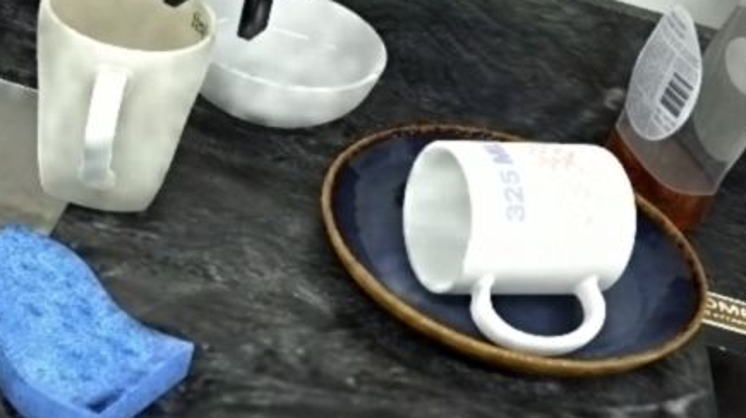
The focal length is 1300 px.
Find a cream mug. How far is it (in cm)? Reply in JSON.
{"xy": [98, 105], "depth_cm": 62.2}
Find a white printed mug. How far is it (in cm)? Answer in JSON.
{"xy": [457, 238], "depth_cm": 72.5}
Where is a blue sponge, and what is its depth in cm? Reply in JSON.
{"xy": [28, 286], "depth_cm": 61.1}
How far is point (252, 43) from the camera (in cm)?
88.1
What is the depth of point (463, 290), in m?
0.671
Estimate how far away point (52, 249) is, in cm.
63.8
